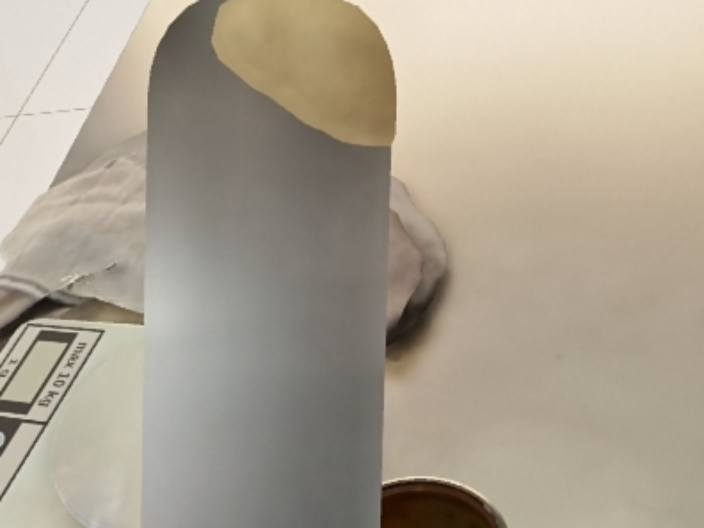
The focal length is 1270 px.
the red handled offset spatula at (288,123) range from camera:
14.4 cm.
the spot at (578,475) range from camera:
57.5 cm.
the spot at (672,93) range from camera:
77.6 cm.
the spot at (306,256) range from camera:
14.5 cm.
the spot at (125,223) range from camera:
77.2 cm.
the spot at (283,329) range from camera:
14.5 cm.
